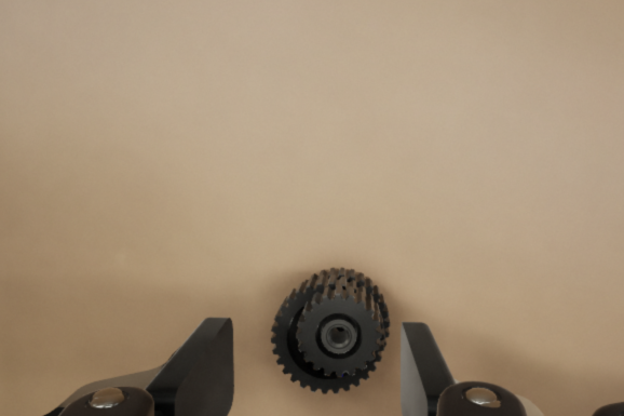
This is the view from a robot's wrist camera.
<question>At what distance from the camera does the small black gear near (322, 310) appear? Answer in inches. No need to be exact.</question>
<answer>4 inches</answer>
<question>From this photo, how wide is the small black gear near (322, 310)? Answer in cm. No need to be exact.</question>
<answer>2 centimeters</answer>
